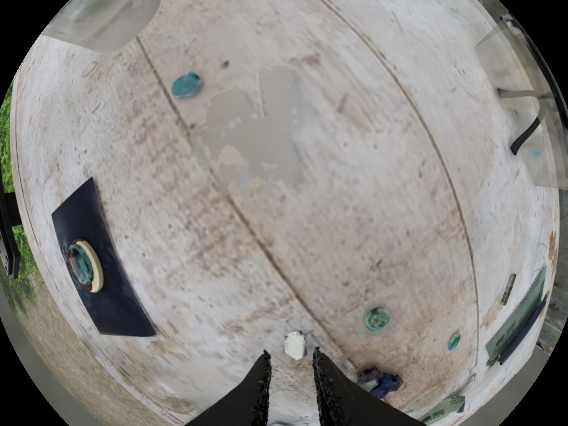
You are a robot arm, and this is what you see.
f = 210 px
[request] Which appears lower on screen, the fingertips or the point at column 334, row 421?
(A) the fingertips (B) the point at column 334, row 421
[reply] (B)
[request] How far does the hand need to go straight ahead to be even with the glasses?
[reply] 1 cm.
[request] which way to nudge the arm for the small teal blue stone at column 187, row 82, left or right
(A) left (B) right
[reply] (A)
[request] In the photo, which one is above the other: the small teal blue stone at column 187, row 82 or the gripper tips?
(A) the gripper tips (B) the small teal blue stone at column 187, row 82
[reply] (B)
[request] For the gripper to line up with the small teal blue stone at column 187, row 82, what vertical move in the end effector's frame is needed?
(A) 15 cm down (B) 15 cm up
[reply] (B)
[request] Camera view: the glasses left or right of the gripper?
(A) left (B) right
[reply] (B)
